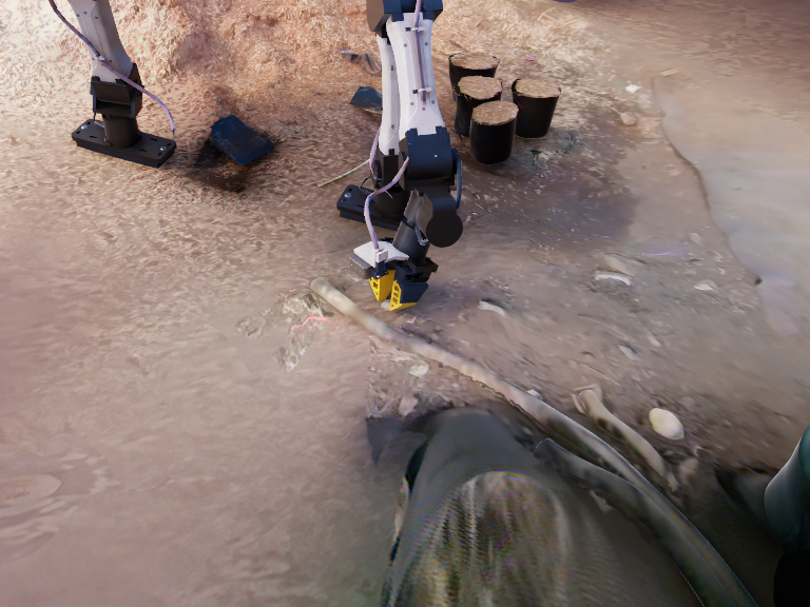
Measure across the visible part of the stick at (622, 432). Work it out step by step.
Real size ≈ 20.0 cm
Edges: (580, 393), (682, 488)
Apparent size = √((682 - 580)² + (488 - 393)²) = 139 px
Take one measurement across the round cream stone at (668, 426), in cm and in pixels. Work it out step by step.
Real size ≈ 5.8 cm
Edges: (651, 409), (681, 439)
Apparent size = √((681 - 651)² + (439 - 409)²) = 42 px
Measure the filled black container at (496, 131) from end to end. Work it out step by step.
Real size ≈ 12.8 cm
Edges: (487, 164), (496, 101)
Apparent size = √((496 - 487)² + (164 - 101)²) = 64 px
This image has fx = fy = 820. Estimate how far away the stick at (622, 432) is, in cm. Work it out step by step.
Distance from the camera = focal length · real size / apparent size = 820 · 20.0 / 139 = 118.0 cm
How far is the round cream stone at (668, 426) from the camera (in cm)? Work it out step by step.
Distance from the camera = focal length · real size / apparent size = 820 · 5.8 / 42 = 113.2 cm
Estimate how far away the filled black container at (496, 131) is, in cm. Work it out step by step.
Distance from the camera = focal length · real size / apparent size = 820 · 12.8 / 64 = 164.0 cm
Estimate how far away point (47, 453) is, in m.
1.133
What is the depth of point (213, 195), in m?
1.543
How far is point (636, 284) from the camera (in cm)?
142.0
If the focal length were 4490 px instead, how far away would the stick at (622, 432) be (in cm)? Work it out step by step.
Distance from the camera = focal length · real size / apparent size = 4490 · 20.0 / 139 = 646.0 cm
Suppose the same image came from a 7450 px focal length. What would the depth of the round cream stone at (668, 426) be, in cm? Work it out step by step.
Distance from the camera = focal length · real size / apparent size = 7450 · 5.8 / 42 = 1028.8 cm
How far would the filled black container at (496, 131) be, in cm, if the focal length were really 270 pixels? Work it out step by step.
Distance from the camera = focal length · real size / apparent size = 270 · 12.8 / 64 = 54.0 cm
